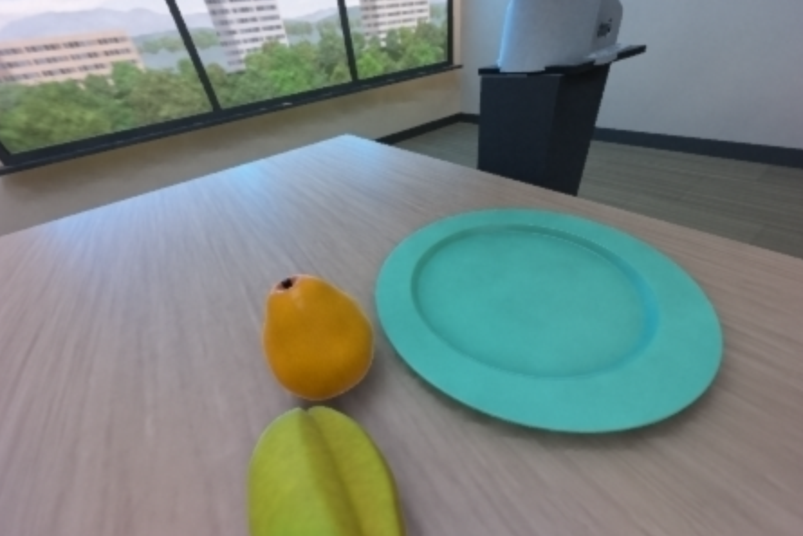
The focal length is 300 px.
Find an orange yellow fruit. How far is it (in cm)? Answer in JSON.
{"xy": [305, 341], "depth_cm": 16.8}
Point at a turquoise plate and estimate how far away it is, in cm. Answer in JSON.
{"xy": [495, 347], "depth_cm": 21.1}
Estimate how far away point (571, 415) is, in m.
0.161
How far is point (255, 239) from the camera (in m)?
0.397
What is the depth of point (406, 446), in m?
0.172
